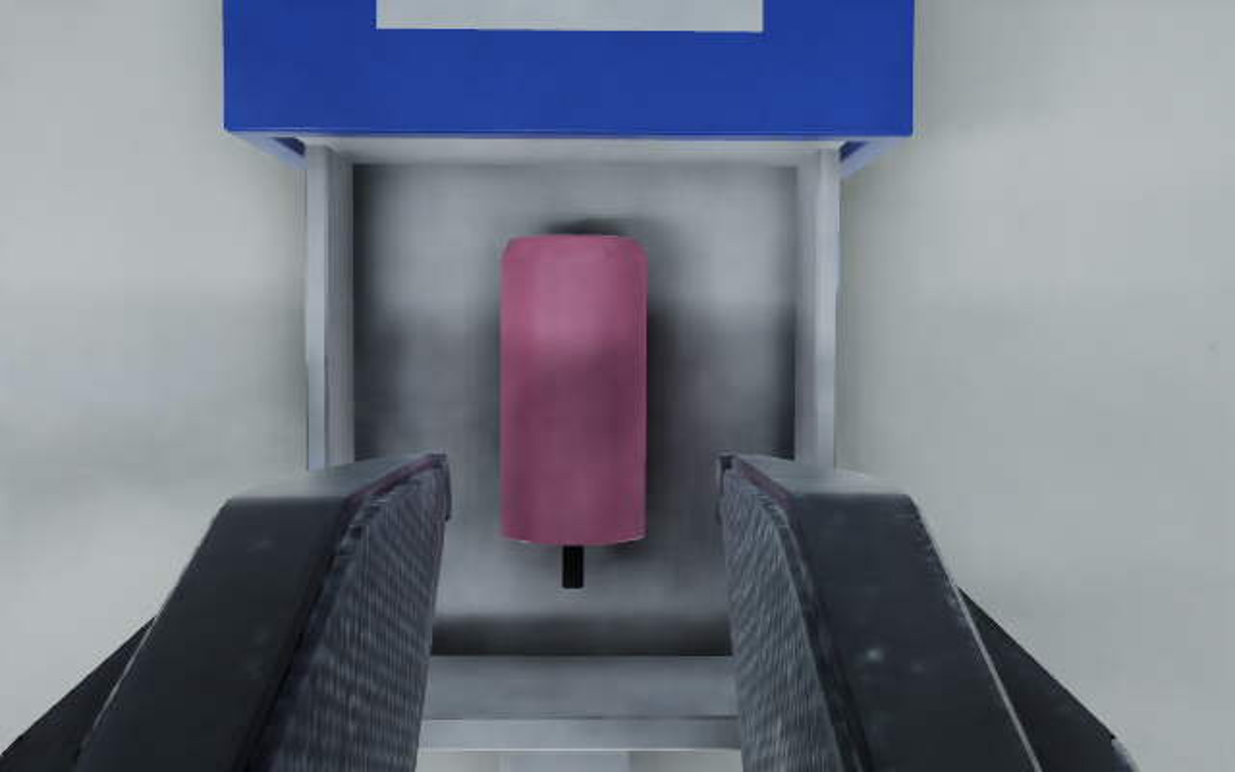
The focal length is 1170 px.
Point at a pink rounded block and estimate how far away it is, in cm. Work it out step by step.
Position in the image: (572, 498)
Opposite edges: (573, 235), (573, 588)
Size in pixels = 588 - 235 = 353 px
Physical size ≈ 3.2 cm
Distance = focal length * physical size / size in pixels = 1170 * 3.2 / 353 = 10.6 cm
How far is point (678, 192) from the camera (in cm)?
11.3
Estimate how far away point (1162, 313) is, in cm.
12.4
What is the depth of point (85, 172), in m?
0.122
